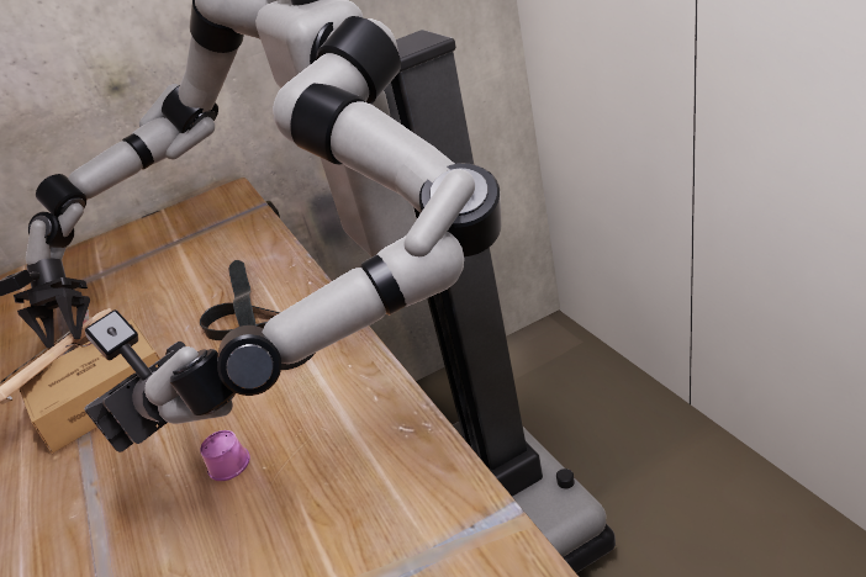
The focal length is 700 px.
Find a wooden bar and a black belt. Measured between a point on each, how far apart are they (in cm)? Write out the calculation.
Wooden bar: at (27, 372), depth ≈ 108.0 cm
Black belt: at (237, 275), depth ≈ 134.8 cm
Difference across the image ≈ 31.1 cm
Depth difference = 134.8 - 108.0 = 26.8 cm
Total distance = √(difference across the image² + depth difference²) = √(31.1² + 26.8²) = 41.1 cm
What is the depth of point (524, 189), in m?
2.147
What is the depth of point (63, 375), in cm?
110.4
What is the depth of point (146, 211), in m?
1.714
